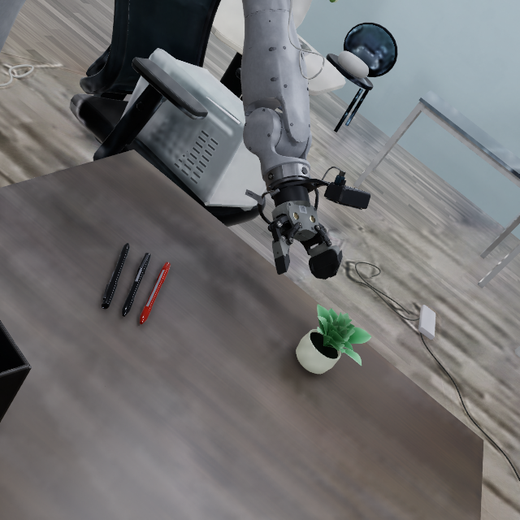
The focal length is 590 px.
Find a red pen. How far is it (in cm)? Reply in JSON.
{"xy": [164, 271], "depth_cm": 85.2}
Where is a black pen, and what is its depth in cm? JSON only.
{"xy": [125, 306], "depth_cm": 75.3}
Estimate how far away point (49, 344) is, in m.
0.654
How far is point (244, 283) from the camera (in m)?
0.972
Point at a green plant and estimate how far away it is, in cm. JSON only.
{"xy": [332, 340], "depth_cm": 85.2}
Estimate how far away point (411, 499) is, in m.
0.805
